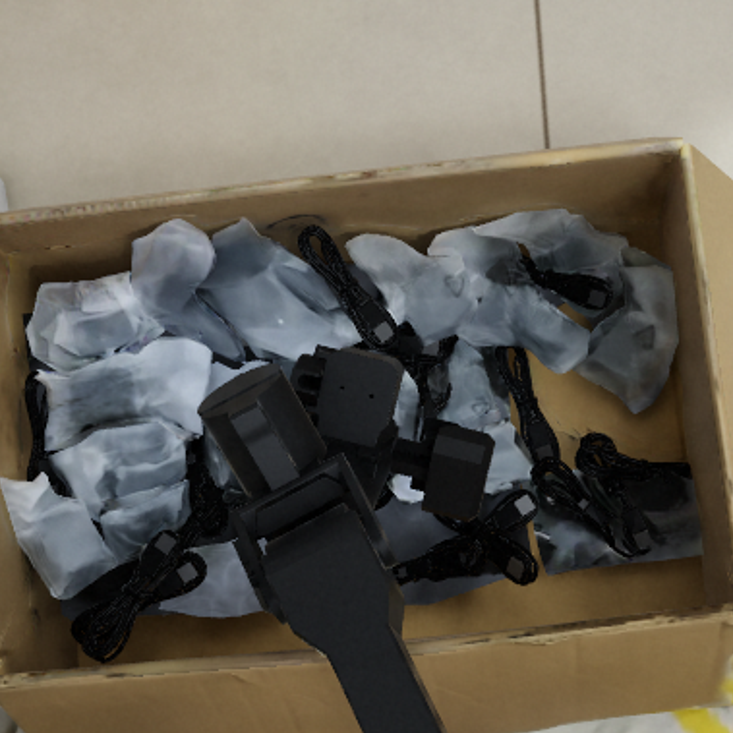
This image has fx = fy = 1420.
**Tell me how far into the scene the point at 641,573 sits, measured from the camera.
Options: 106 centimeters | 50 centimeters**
106 centimeters

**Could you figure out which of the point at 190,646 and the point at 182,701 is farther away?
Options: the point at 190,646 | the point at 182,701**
the point at 190,646

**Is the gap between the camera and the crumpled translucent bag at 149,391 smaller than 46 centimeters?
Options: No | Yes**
No

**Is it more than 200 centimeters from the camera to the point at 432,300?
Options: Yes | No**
No

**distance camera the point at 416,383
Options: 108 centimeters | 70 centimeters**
108 centimeters

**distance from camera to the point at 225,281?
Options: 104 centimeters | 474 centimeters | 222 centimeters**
104 centimeters

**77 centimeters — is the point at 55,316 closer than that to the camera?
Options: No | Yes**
No

